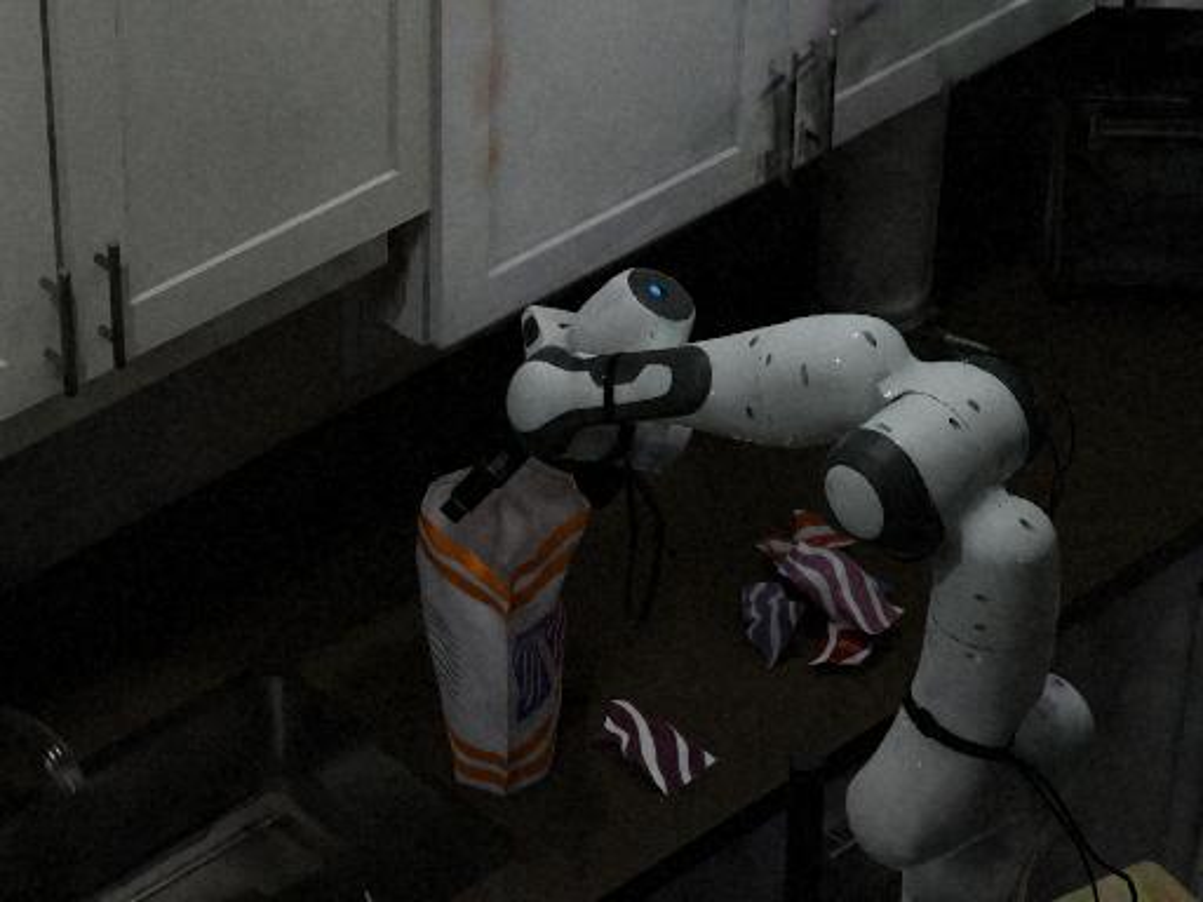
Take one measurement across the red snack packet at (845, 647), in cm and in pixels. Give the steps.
Physical size ≈ 4.9 cm
Opposite edges: (822, 640), (869, 655)
Size in pixels = √((869 - 822)² + (655 - 640)²) = 49 px
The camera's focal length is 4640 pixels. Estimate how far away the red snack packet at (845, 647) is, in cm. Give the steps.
Distance = focal length × physical size / size in pixels = 4640 × 4.9 / 49 = 464.0 cm
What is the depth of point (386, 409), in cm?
485.3
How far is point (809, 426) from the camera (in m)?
3.961
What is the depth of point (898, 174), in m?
4.983
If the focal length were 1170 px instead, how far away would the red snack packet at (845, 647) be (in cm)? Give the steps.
Distance = focal length × physical size / size in pixels = 1170 × 4.9 / 49 = 117.0 cm
